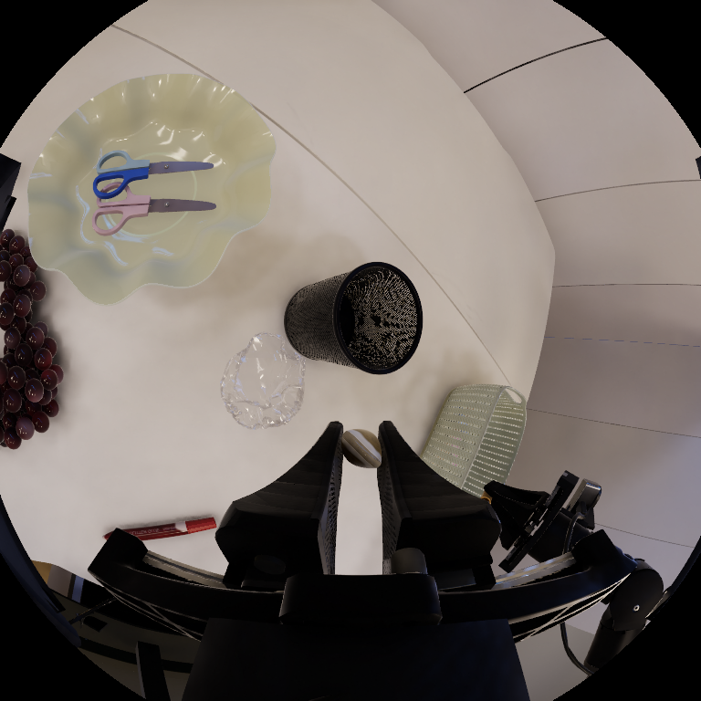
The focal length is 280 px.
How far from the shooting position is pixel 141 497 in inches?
7.50

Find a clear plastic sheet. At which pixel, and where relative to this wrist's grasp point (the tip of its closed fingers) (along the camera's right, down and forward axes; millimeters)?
(266, 366), offset (-79, -25, 117)

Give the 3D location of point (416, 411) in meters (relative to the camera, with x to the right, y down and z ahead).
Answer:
(0.093, 0.085, 0.379)

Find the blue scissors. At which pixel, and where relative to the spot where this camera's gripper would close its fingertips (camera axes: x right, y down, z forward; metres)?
(143, 171), offset (-0.186, -0.197, 0.041)

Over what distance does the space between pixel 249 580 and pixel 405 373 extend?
0.34m

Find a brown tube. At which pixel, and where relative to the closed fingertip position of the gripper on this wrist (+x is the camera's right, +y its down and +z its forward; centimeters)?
(369, 455), offset (0.2, -0.6, -3.5)

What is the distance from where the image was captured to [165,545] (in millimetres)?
199

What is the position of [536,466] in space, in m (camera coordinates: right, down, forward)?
(0.803, 0.503, 0.945)

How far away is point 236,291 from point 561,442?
1.29 metres

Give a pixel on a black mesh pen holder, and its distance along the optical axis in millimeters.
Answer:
(314, 332), 212 millimeters

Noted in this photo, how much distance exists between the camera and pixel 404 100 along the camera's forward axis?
0.34 meters

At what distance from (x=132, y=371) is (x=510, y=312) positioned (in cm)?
64.6

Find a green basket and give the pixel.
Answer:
(467,445)

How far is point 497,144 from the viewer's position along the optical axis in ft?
1.75

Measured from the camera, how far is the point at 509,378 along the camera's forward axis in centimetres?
54.7

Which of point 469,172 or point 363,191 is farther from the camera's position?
point 469,172

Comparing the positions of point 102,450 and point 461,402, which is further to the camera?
point 461,402

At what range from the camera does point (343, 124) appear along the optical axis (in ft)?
0.93

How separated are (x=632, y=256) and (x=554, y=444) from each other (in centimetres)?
82.0

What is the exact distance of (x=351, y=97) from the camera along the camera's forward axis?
0.942ft

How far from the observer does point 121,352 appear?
0.18 m

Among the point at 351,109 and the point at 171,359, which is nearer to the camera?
the point at 171,359
